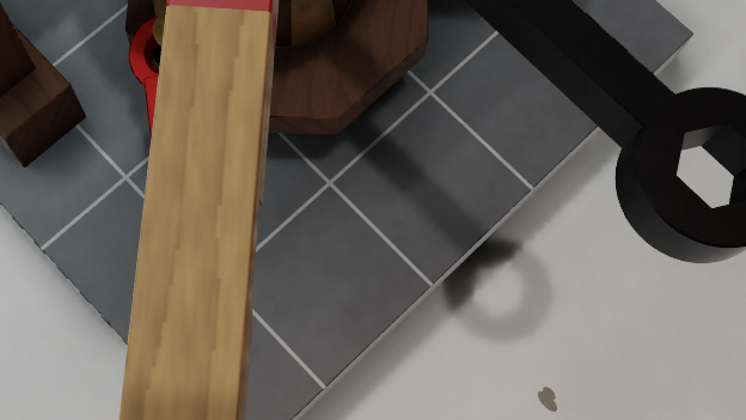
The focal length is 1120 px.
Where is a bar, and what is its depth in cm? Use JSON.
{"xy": [173, 411], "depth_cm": 9.4}
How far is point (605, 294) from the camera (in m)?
0.256
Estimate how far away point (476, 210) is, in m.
0.249
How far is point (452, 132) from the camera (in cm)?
25.5
